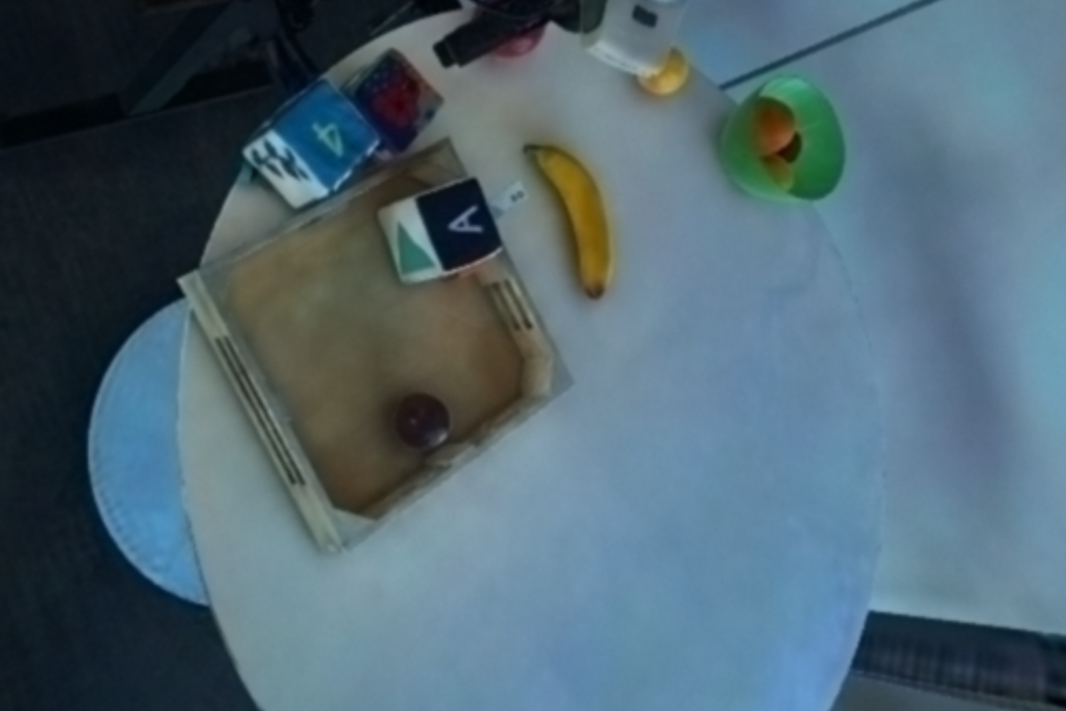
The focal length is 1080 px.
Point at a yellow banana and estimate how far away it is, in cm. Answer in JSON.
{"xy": [566, 165], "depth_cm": 115.8}
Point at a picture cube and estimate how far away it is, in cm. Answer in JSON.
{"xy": [390, 114], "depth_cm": 101.1}
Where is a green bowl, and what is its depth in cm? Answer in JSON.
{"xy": [743, 152], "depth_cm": 124.8}
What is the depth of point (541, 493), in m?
1.106
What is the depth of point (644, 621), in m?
1.136
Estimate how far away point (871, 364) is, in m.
1.374
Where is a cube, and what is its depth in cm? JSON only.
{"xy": [303, 154], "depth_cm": 95.9}
